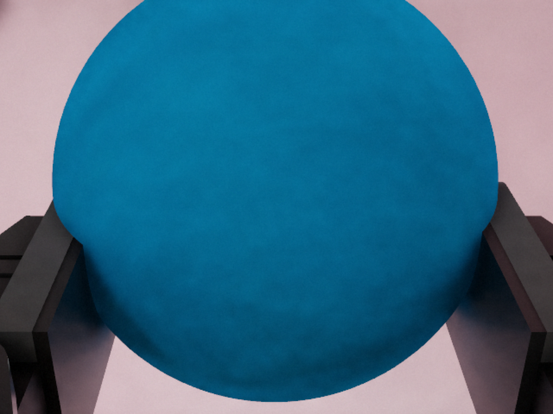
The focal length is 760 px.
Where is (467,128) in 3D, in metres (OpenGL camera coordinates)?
(0.023, 0.009, -0.091)

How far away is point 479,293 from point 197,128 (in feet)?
0.138

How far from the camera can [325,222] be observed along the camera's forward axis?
0.081 meters

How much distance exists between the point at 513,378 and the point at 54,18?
0.530 feet

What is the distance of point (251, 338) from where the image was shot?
3.41 inches

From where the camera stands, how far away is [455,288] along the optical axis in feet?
0.311

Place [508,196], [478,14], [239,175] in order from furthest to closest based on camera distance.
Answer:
[478,14] > [508,196] > [239,175]

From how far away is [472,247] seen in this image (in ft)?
0.308

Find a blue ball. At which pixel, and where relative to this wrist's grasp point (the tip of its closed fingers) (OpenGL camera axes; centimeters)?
(308, 160), offset (0.2, 1.1, 3.1)

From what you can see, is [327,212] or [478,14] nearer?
[327,212]

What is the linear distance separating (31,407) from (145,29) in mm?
45

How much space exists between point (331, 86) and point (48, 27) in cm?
14.2

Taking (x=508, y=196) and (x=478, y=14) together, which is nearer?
(x=508, y=196)

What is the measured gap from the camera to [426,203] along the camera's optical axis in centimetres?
8.6

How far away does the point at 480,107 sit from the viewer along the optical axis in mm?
97

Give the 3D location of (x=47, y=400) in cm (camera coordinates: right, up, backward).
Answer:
(-2.5, -2.1, -8.2)

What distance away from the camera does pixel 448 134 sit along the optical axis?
0.289 feet

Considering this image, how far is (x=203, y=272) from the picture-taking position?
83mm
